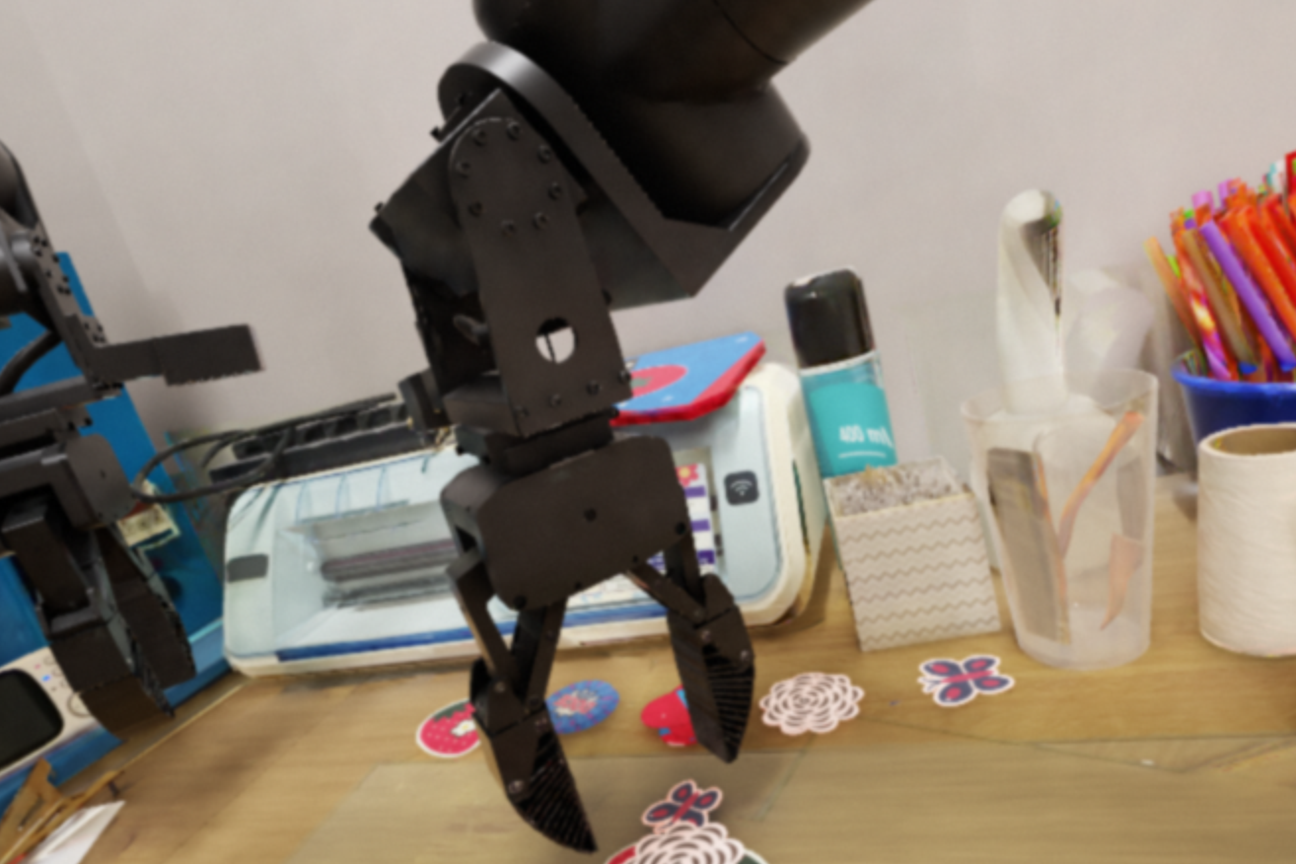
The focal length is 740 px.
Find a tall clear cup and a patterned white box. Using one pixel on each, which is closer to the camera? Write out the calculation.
Tall clear cup: at (1083, 452), depth ≈ 33.8 cm
Patterned white box: at (926, 557), depth ≈ 43.1 cm
Compare the depths: 33.8 < 43.1
Answer: tall clear cup
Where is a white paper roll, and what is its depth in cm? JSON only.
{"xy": [1271, 525], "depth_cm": 33.8}
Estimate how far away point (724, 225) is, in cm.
27.5
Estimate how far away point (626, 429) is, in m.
0.532
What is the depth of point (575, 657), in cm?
54.9
